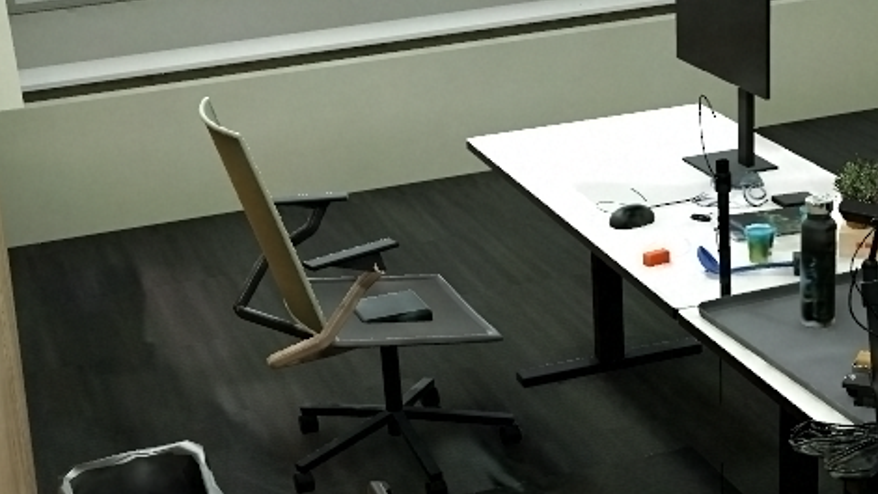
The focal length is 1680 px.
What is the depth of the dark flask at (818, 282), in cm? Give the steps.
Real size ≈ 23.9 cm
Edge pixels: (818, 214), (818, 328)
Size in pixels = 328 - 214 = 114 px
Distance from the camera = focal length · real size / size in pixels = 1680 · 23.9 / 114 = 352.2 cm
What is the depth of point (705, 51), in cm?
454.3
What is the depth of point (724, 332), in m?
3.479
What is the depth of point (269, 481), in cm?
467.5
